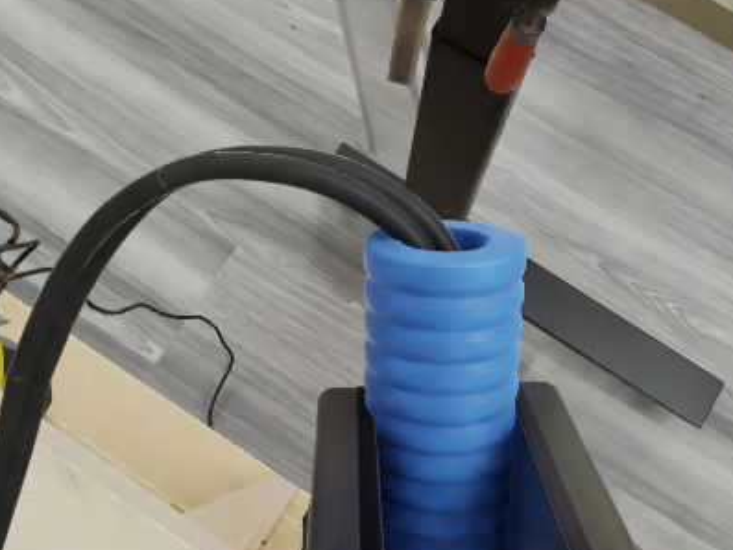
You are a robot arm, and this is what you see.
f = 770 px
Along the viewing direction, how far away is the point at (207, 35)? Answer: 133cm.
Please determine how far apart the point at (691, 536) and the point at (619, 473) are. Answer: 14cm.
Find the depth of the point at (621, 412). Answer: 121cm.
Please tell me the depth of the point at (691, 536) as seen from the camera. Answer: 117cm.
Can you measure the point at (207, 35) to the point at (545, 56)? Answer: 58cm.
